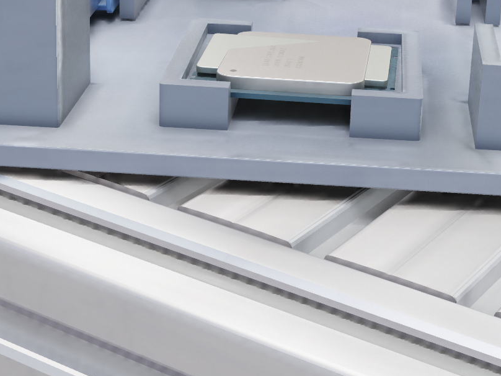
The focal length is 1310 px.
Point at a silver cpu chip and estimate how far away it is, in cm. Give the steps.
Location: (229, 60)
Endpoints: (198, 61), (396, 73)
Span in pixels = sqrt((396 - 198)**2 + (73 - 61)**2) = 198 px
True span ~ 5.2 cm
Depth = focal length * true span / span in pixels = 1310 * 5.2 / 198 = 34.4 cm
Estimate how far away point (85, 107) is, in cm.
33.8
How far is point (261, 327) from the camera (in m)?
0.255
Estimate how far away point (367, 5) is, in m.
0.445
